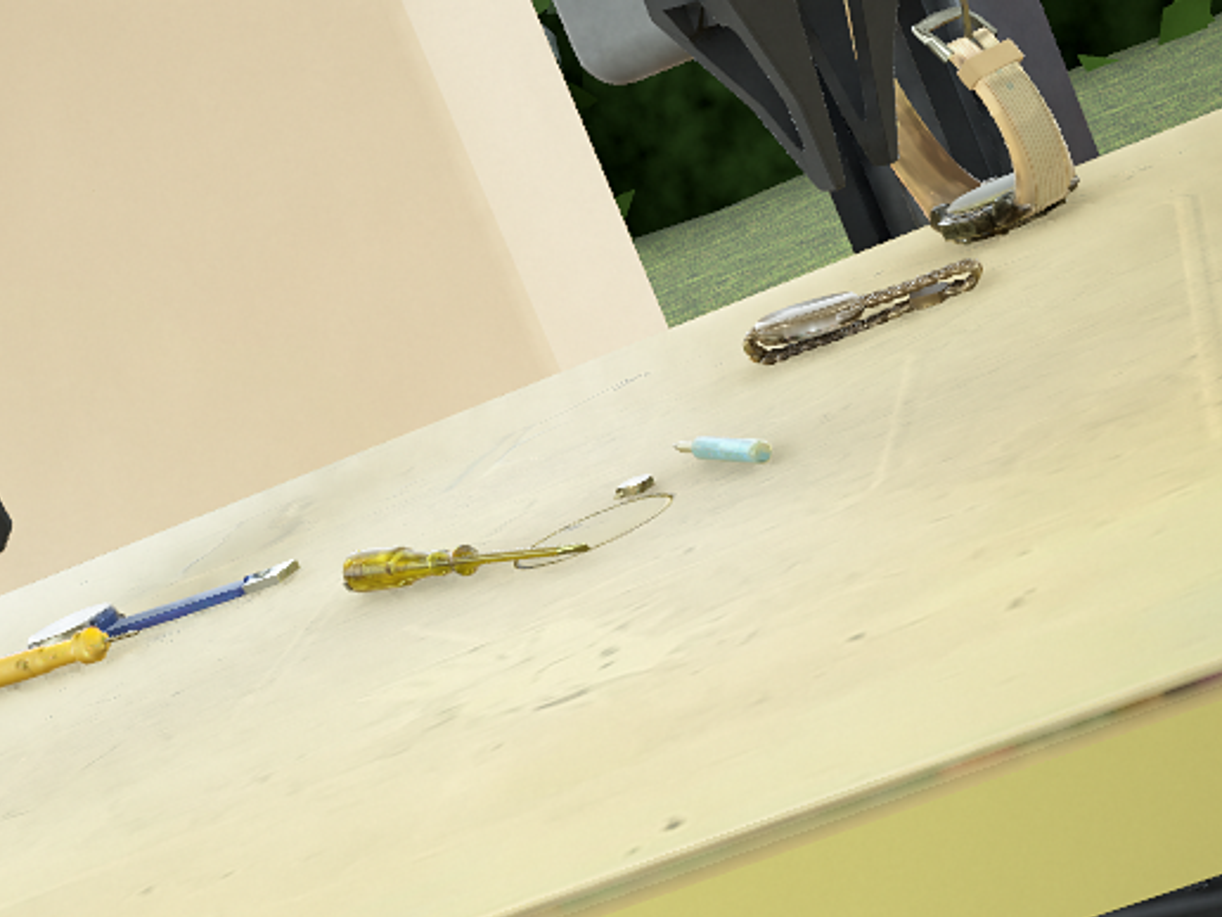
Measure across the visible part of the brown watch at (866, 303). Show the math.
True size ≈ 8.4 cm
Edge pixels: (743, 349), (979, 262)
Apparent size = sqrt((979 - 743)^2 + (349 - 262)^2) = 252 px
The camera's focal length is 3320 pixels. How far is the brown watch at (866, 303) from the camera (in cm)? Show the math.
Depth = focal length * true size / apparent size = 3320 * 8.4 / 252 = 110.7 cm
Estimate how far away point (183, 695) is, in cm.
100.0
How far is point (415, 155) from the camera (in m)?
2.612
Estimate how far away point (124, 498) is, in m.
2.738
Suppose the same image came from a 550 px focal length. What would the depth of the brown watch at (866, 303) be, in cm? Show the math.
Depth = focal length * true size / apparent size = 550 * 8.4 / 252 = 18.3 cm
